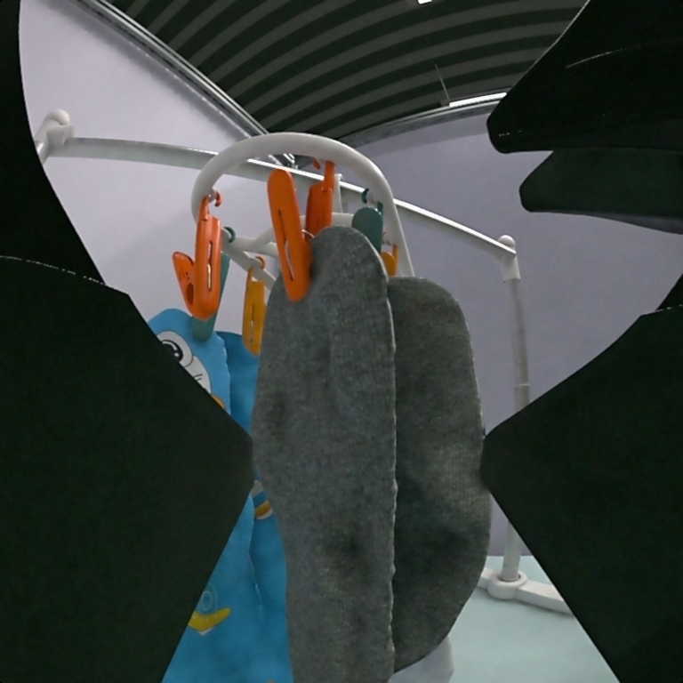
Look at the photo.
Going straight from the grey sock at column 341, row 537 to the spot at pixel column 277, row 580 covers 0.141 m.
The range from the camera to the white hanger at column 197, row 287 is 0.152 m.
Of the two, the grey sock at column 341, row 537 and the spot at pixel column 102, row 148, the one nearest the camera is the grey sock at column 341, row 537.
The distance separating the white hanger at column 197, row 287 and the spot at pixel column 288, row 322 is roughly 0.051 m.
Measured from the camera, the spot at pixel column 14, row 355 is 0.018 m away.
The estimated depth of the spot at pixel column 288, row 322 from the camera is 0.146 m.
